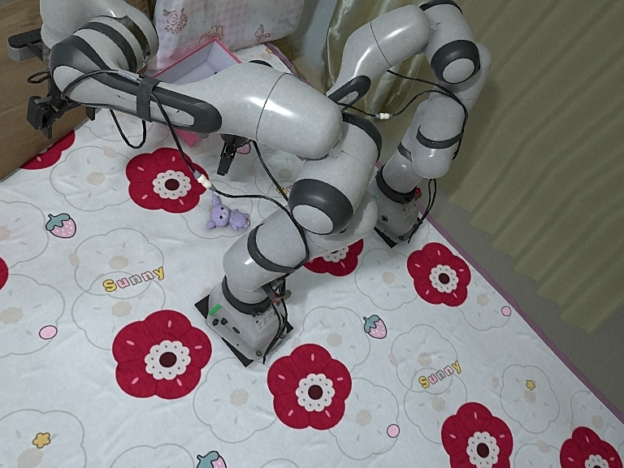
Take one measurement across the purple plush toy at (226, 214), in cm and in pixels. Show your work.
Real span ≈ 10.3 cm
Opposite edges: (211, 211), (246, 218)
Span in pixels = √((246 − 211)² + (218 − 211)²) = 36 px
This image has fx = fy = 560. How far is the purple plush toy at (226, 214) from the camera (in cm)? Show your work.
Distance = focal length × real span / span in pixels = 560 × 10.3 / 36 = 160.2 cm
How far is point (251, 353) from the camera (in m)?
1.399
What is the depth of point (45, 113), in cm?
101.1
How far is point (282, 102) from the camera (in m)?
0.798
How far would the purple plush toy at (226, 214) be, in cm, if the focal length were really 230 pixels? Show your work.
Distance = focal length × real span / span in pixels = 230 × 10.3 / 36 = 65.8 cm
